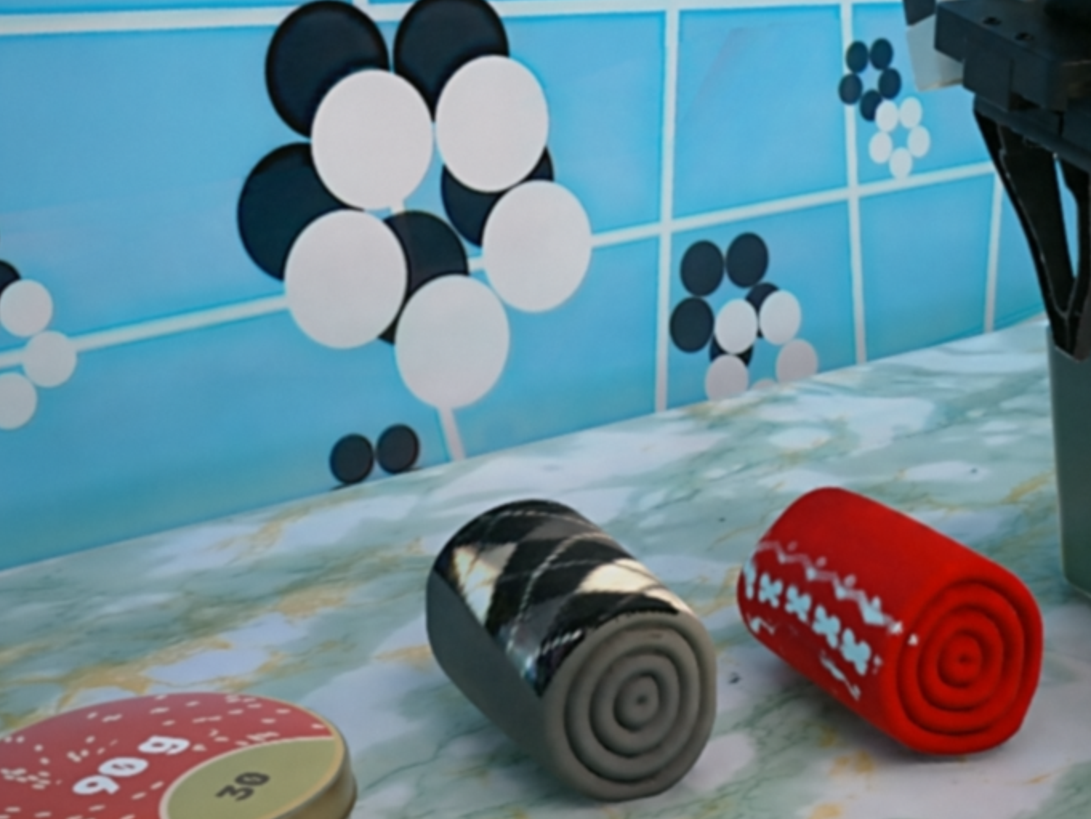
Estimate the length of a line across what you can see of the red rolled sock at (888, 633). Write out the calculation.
Actual size ≈ 5.4 cm
Edge pixels: (846, 704), (947, 537)
Size in pixels = sqrt((947 - 846)^2 + (704 - 537)^2) = 195 px
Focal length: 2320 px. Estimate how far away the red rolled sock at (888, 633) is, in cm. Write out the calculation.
Depth = focal length * actual size / size in pixels = 2320 * 5.4 / 195 = 64.2 cm
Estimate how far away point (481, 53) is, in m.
0.954
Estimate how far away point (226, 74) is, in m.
0.886
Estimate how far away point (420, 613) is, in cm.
76.1
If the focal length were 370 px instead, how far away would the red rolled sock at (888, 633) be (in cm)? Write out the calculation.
Depth = focal length * actual size / size in pixels = 370 * 5.4 / 195 = 10.2 cm
